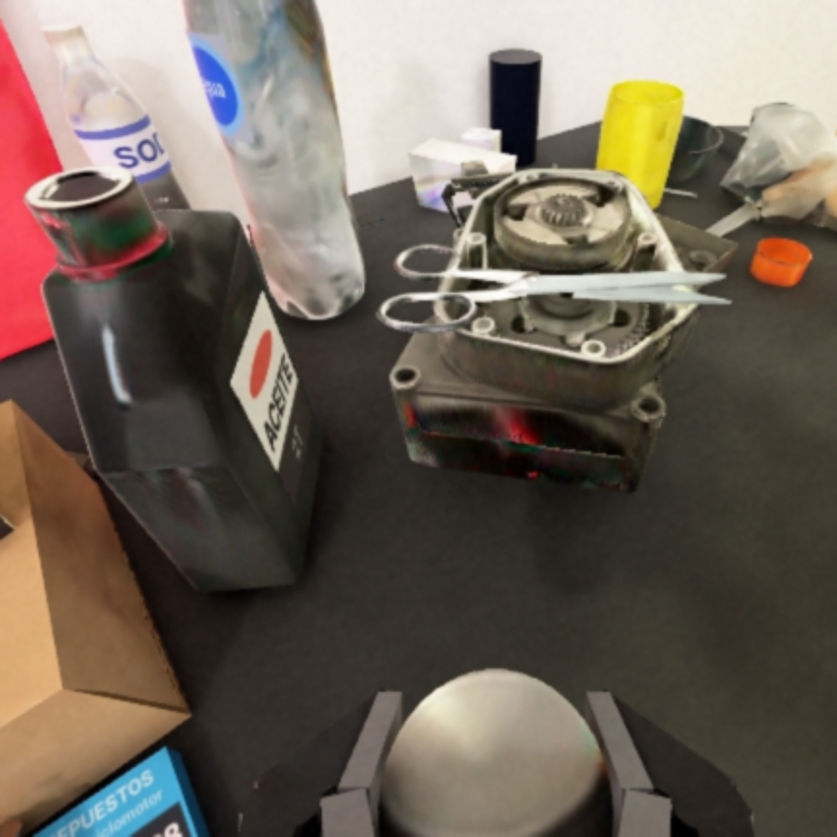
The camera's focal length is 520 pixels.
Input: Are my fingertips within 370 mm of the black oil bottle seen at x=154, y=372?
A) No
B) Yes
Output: B
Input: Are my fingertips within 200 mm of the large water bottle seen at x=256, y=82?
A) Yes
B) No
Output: B
